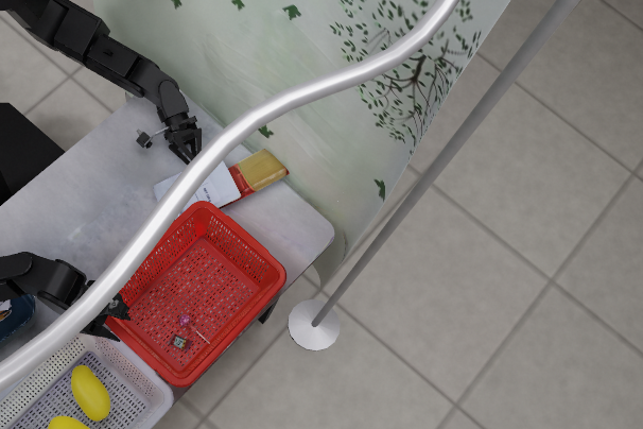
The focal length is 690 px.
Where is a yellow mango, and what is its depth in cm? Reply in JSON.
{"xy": [90, 393], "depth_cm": 140.9}
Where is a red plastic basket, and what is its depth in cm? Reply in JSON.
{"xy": [179, 375], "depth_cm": 144.6}
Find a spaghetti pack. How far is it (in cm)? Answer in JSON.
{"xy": [267, 170], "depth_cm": 163.7}
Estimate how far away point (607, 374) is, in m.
2.392
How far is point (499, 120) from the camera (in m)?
2.652
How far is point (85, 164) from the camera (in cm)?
162.0
